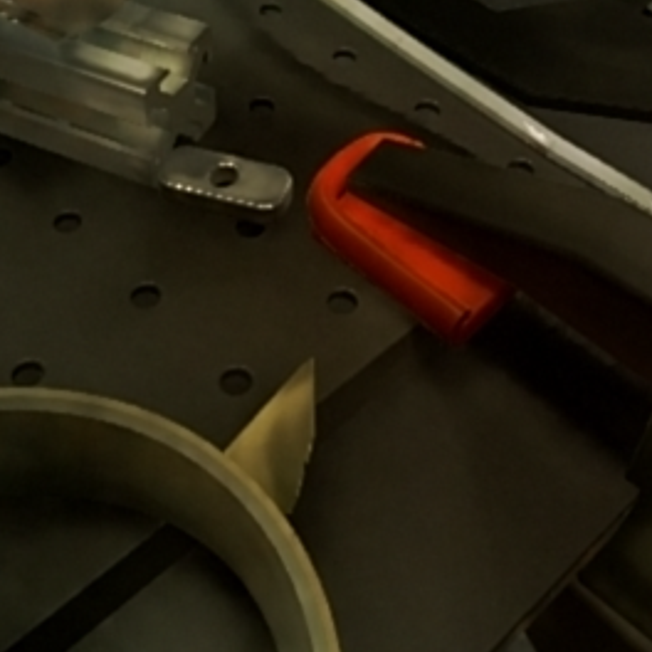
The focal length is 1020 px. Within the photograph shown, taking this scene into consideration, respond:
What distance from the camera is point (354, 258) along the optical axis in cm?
18.6

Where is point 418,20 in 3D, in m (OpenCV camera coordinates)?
(0.023, -0.077, 0.253)

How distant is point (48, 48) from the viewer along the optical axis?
7.56 inches

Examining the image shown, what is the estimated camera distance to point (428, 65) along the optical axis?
0.196 m

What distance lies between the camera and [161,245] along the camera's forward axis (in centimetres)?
19.5

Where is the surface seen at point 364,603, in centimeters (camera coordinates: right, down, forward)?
(0.6, 4.3, 16.7)

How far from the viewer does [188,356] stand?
179 millimetres

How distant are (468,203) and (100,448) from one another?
74mm

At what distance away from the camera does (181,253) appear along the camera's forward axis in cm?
19.4

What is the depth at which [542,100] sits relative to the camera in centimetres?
23.7

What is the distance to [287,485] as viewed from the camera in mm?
153
